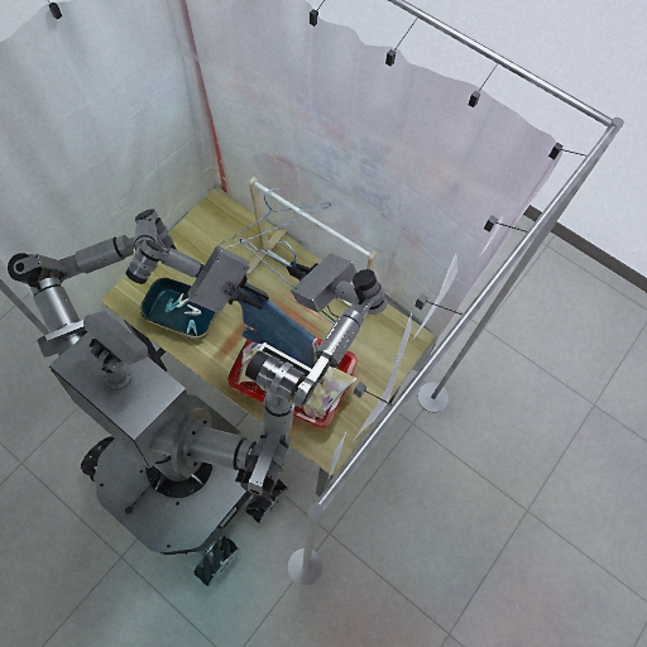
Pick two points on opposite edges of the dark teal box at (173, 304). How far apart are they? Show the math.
Actual size: about 25.6 cm
Edge pixels: (145, 294), (214, 320)
Apparent size = sqrt((214 - 145)^2 + (320 - 294)^2) = 74 px
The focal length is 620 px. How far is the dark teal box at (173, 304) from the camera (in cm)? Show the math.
Depth = focal length * actual size / apparent size = 620 * 25.6 / 74 = 214.5 cm
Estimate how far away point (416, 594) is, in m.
2.474
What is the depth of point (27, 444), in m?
2.661
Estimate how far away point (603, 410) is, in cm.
281.5
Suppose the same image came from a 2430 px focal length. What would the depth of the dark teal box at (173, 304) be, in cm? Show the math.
Depth = focal length * actual size / apparent size = 2430 * 25.6 / 74 = 840.6 cm
